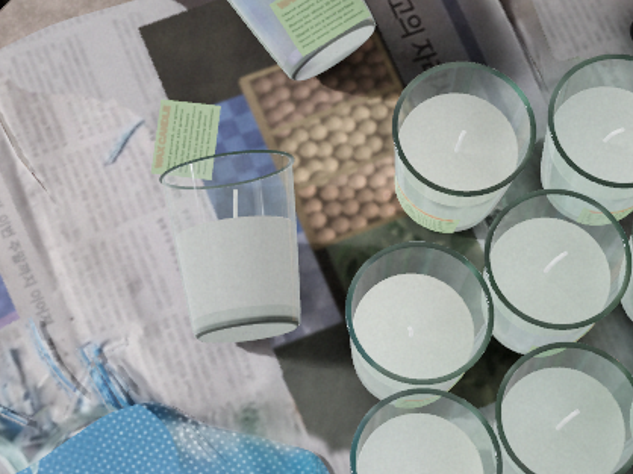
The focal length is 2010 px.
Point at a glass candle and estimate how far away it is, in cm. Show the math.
Location: (238, 215)
Endpoints: (226, 153), (233, 341)
Span in pixels = sqrt((233 - 226)**2 + (341 - 153)**2) = 188 px
Physical span ~ 9.6 cm
Distance from the camera = focal length * physical span / span in pixels = 2010 * 9.6 / 188 = 102.6 cm
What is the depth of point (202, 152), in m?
1.061
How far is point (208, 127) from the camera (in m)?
1.066
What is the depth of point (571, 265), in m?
0.983
